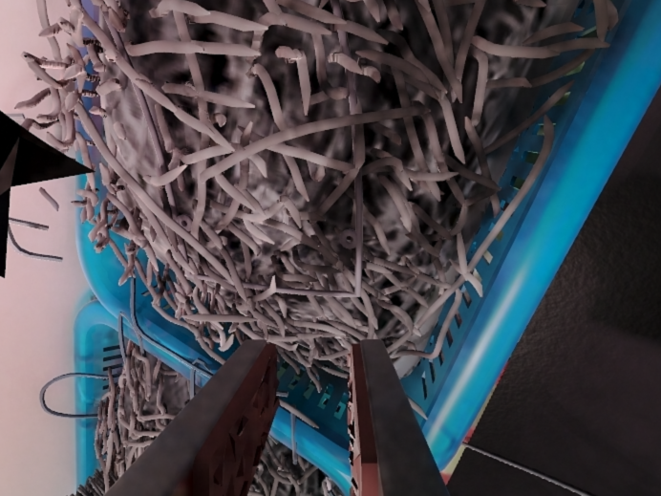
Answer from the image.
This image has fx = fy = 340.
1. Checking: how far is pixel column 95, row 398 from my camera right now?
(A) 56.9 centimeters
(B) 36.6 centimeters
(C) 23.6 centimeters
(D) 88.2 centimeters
(C)
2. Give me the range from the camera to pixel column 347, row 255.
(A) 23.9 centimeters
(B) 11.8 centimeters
(B)
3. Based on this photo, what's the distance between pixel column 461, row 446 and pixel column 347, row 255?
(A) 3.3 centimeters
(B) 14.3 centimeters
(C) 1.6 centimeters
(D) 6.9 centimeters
(B)
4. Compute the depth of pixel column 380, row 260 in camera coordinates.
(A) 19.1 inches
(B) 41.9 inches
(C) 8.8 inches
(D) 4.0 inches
(D)
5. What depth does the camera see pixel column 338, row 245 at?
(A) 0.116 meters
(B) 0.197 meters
(A)
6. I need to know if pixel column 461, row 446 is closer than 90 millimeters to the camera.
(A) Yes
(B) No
(B)
